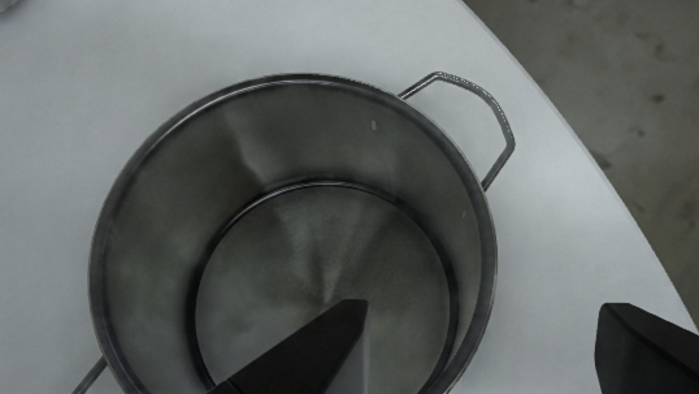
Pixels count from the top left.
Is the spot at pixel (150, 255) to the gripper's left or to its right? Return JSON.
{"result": "left"}

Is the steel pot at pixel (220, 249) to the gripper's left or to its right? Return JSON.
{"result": "left"}

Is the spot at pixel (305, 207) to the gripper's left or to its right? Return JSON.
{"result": "left"}

